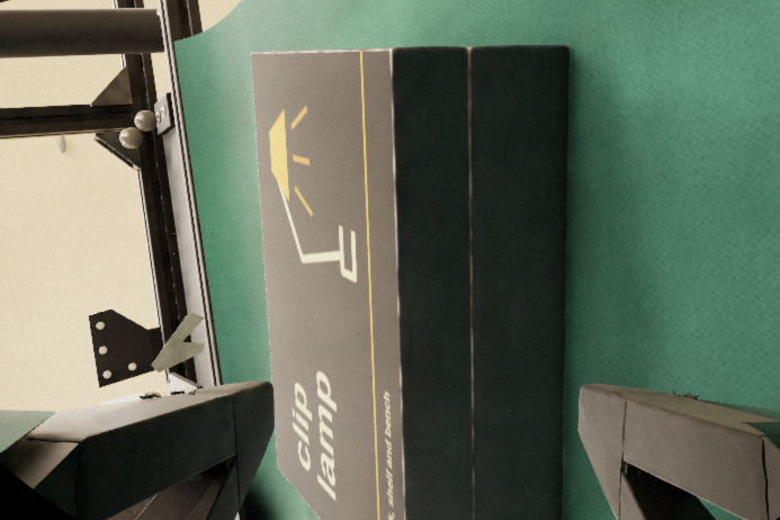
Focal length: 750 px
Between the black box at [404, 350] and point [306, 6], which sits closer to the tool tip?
the black box at [404, 350]
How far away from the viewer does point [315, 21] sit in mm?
approximately 314 millimetres
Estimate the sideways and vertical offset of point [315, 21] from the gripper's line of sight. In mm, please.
48 millimetres left, 81 millimetres up
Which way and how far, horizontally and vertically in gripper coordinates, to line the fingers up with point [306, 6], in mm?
52 millimetres left, 88 millimetres up
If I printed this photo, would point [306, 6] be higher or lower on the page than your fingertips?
higher
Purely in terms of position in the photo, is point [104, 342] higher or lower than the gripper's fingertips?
higher
